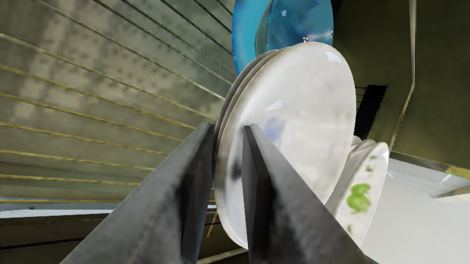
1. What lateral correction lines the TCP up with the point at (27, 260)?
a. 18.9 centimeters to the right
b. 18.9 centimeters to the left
b.
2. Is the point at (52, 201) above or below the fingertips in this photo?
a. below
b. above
a.
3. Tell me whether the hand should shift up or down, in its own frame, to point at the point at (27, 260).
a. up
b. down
b.
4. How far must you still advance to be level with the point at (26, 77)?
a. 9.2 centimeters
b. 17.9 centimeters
a.
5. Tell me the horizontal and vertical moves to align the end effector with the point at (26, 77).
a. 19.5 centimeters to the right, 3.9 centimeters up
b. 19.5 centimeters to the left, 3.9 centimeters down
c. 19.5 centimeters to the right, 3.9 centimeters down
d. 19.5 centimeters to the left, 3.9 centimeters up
d.
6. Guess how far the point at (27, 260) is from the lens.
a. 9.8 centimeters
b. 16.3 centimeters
b.
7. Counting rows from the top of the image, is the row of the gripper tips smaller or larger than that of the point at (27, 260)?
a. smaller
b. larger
a.
